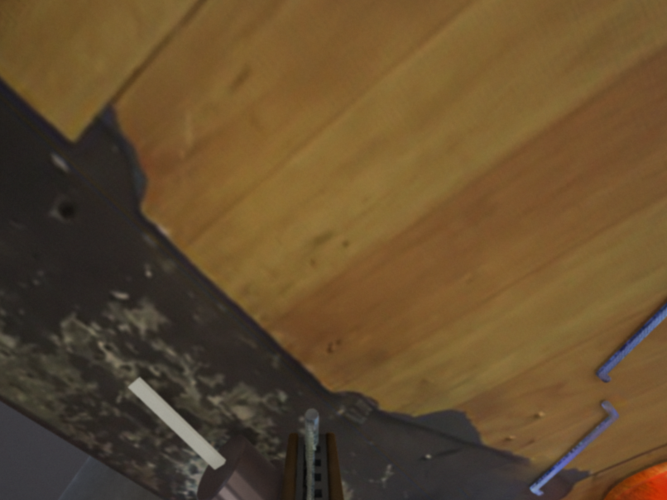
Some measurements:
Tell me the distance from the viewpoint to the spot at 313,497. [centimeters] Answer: I'd estimate 10.1 centimeters.
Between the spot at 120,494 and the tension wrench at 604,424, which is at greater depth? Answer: Farther: the spot at 120,494
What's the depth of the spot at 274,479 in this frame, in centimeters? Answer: Maybe 13.6 centimeters.
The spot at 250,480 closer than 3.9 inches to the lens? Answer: nope
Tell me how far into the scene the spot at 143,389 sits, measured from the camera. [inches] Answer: It's about 4.6 inches away.
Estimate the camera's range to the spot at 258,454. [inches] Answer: Approximately 5.4 inches.
